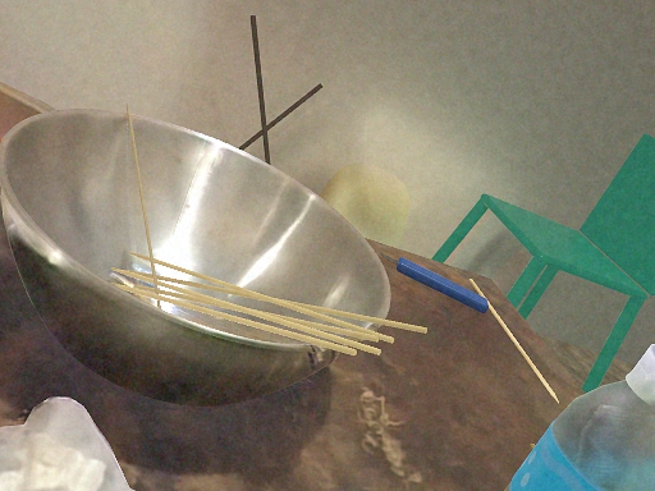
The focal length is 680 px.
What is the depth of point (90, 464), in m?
0.287
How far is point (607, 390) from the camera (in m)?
0.290
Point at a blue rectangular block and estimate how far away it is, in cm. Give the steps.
Location: (430, 278)
Edge pixels: (381, 254), (488, 308)
Size in the image = √((488 − 381)² + (308 − 254)²) = 120 px
True size ≈ 13.0 cm
Distance from the camera = focal length × true size / size in the image = 680 × 13.0 / 120 = 73.7 cm
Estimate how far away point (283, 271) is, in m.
0.510
